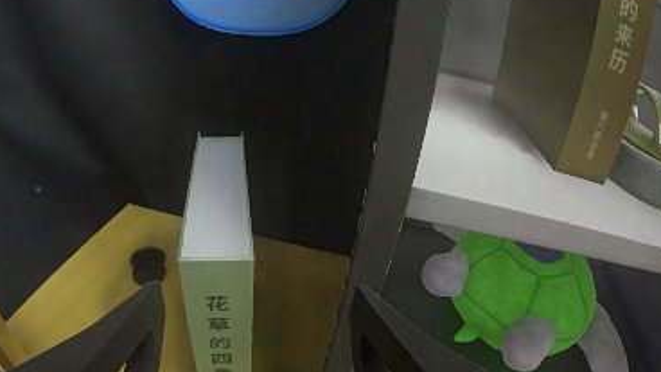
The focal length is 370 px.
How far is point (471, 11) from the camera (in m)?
0.32
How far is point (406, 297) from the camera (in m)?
0.36
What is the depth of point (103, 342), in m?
0.07
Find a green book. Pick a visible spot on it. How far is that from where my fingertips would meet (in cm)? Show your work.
Where the fingertips would meet: at (257, 300), depth ≈ 10.9 cm
Green book: at (211, 317), depth ≈ 21.9 cm
Ahead = object depth - fingertip depth = 21.9 - 10.9 = 11.0 cm
Right of the fingertips ≈ -3.6 cm
Down from the fingertips ≈ 4.1 cm
Distance = sqrt(ahead^2 + right^2 + down^2) = sqrt(11.0^2 + (-3.6)^2 + 4.1^2) = 12.3 cm
